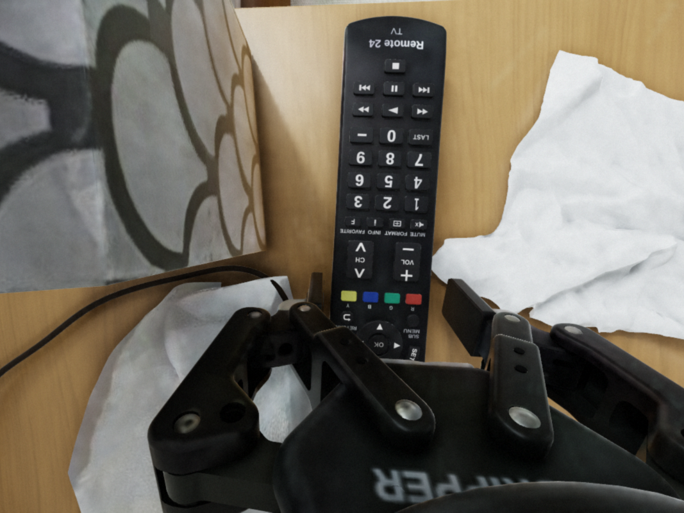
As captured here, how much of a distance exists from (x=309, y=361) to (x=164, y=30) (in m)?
0.11

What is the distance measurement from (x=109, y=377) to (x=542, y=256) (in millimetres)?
245

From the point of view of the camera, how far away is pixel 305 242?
0.18m

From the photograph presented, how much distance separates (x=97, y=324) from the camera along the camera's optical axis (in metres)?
0.17

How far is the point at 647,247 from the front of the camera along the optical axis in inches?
6.91

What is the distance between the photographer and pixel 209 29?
0.10 meters

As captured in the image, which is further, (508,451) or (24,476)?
(24,476)

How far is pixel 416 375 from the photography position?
0.09m

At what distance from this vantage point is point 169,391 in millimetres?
148

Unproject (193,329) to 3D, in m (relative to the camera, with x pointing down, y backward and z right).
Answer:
(0.037, -0.147, -0.075)

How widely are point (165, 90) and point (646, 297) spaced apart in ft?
0.82

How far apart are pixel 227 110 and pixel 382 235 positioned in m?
0.09

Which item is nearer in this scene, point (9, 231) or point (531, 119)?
point (9, 231)

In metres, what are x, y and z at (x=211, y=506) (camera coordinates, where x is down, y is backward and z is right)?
(0.058, -0.068, -0.030)

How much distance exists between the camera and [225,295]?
0.514ft

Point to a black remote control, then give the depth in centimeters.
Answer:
(405, 122), 15.0 centimeters

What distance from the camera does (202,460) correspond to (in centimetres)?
6.3

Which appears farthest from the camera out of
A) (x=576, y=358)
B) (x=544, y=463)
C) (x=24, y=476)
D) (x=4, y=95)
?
(x=24, y=476)
